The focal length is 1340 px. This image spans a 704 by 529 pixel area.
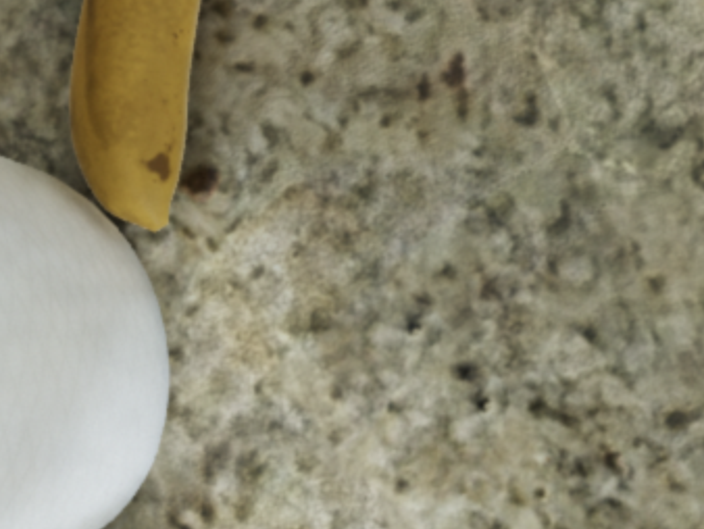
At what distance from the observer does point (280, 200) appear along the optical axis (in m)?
0.44

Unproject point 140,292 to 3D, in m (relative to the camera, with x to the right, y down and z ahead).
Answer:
(-0.066, 0.009, 0.427)

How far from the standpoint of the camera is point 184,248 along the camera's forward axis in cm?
44.4

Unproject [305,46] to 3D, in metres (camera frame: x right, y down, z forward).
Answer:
(-0.015, -0.070, 0.442)

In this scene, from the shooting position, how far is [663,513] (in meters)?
0.42

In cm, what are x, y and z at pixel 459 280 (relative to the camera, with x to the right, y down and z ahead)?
(3.5, 0.5, 43.2)

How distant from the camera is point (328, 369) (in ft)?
1.43

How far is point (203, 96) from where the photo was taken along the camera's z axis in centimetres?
44.6

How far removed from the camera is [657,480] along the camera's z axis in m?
0.42

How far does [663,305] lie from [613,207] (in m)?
0.04

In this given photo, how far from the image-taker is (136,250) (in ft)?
1.47

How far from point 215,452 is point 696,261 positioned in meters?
0.17

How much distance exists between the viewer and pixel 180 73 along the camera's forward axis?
16.67 inches

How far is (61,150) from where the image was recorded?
452mm

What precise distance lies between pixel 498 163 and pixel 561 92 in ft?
0.10
